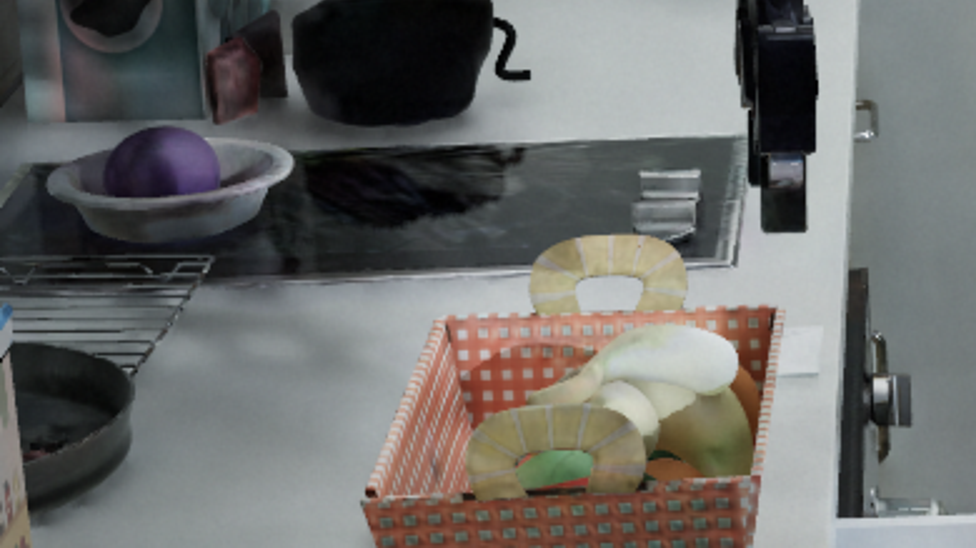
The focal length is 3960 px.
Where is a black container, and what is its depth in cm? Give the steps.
Position in the image: (436, 43)
Opposite edges: (292, 65), (515, 43)
Apparent span = √((515 − 292)² + (65 − 43)²) = 224 px
True span ≈ 16.0 cm
Depth = focal length × true span ÷ apparent span = 3960 × 16.0 ÷ 224 = 282.9 cm
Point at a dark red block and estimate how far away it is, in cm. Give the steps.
Position in the image: (236, 101)
Opposite edges: (231, 40), (240, 119)
Apparent span = √((240 − 231)² + (119 − 40)²) = 80 px
True span ≈ 5.7 cm
Depth = focal length × true span ÷ apparent span = 3960 × 5.7 ÷ 80 = 282.1 cm
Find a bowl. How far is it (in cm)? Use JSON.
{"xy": [71, 186], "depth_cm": 255.2}
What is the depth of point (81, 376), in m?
2.22
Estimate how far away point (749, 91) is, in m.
1.85
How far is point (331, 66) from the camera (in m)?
2.79
